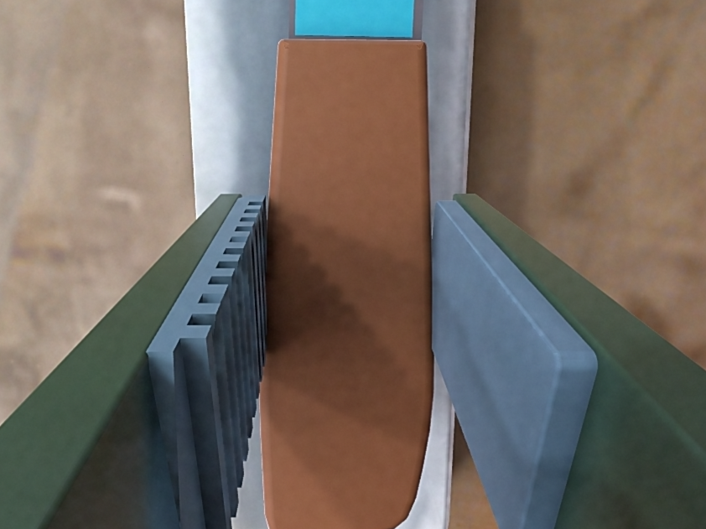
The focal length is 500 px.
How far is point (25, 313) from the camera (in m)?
0.146
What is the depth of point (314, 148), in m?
0.077
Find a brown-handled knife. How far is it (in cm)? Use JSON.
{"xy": [341, 454], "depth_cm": 8.3}
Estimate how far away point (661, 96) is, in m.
0.133
